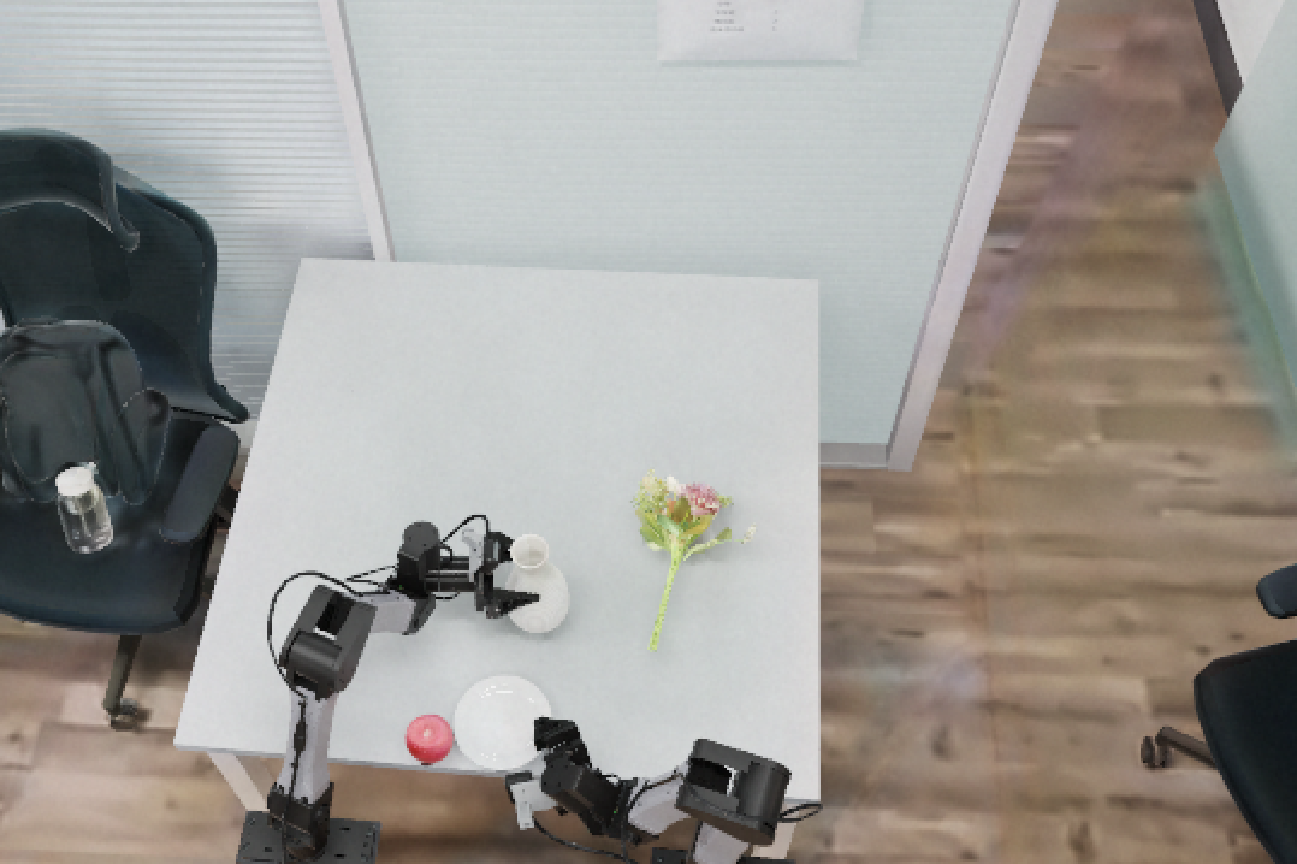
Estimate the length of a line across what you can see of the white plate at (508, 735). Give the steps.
Actual span: about 15.0 cm
Opposite edges: (488, 767), (512, 676)
Apparent span = sqrt((512 - 488)^2 + (767 - 676)^2) = 94 px
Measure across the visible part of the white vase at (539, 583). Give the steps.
Actual span: about 9.2 cm
Opposite edges: (505, 583), (564, 583)
Apparent span = 564 - 505 = 59 px
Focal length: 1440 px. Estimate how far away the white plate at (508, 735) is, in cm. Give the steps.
Depth = focal length * actual span / apparent span = 1440 * 15.0 / 94 = 229.8 cm
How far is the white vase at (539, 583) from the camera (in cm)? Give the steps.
Depth = focal length * actual span / apparent span = 1440 * 9.2 / 59 = 224.5 cm
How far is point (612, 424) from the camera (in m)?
2.580
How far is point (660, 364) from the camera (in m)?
2.649
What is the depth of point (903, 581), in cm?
318.3
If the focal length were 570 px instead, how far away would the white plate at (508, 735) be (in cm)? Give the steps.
Depth = focal length * actual span / apparent span = 570 * 15.0 / 94 = 91.0 cm
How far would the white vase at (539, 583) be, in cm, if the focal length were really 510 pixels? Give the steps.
Depth = focal length * actual span / apparent span = 510 * 9.2 / 59 = 79.5 cm
